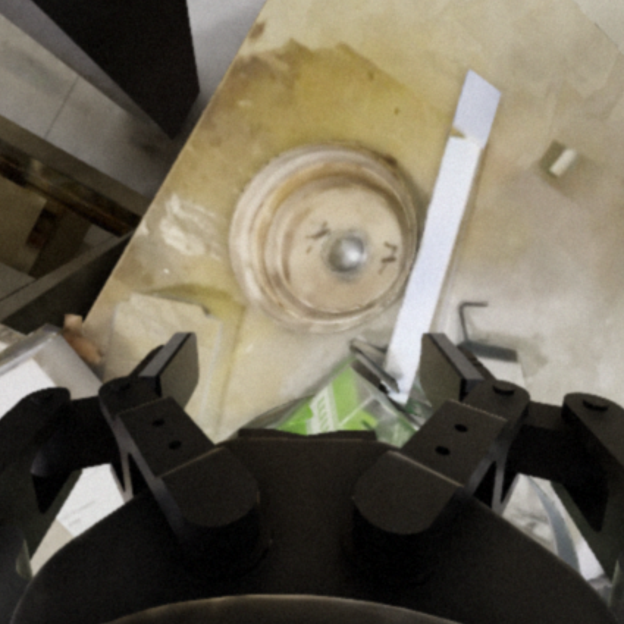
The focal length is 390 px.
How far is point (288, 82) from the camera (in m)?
0.182
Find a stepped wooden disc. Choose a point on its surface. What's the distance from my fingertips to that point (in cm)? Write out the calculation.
Where the fingertips would meet: at (307, 351), depth: about 15.4 cm
Stepped wooden disc: at (325, 229), depth: about 16.9 cm
Forward = object depth - fingertip depth = 16.9 - 15.4 = 1.5 cm
Right of the fingertips: about 0.9 cm
Down from the fingertips: about -4.9 cm
Distance = sqrt(forward^2 + right^2 + down^2) = sqrt(1.5^2 + 0.9^2 + (-4.9)^2) = 5.2 cm
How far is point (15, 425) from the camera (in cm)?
9.0
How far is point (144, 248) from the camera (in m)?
0.188
